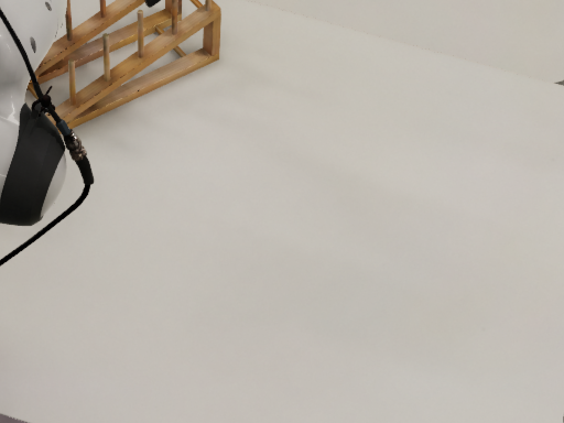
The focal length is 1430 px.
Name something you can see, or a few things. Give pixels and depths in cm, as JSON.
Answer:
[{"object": "wooden plate rack", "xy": [109, 96], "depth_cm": 200.9}]

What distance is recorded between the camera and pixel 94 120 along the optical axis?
1.997 meters

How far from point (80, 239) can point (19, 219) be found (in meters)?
0.489

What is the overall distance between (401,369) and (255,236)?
0.274m

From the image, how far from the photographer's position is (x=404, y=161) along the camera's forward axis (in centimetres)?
199.0

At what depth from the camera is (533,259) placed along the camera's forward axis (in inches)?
74.56

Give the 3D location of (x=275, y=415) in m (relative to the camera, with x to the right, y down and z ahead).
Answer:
(-0.007, 0.246, 1.709)

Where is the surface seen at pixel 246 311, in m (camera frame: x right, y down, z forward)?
(-0.045, 0.126, 1.805)

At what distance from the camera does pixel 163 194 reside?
1919 millimetres

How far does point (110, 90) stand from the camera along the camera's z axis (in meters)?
1.982

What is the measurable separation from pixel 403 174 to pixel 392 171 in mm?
16

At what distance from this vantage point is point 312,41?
6.995 ft

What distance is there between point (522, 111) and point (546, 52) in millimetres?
139

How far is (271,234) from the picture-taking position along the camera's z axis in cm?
188.9

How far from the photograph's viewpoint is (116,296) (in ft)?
5.920
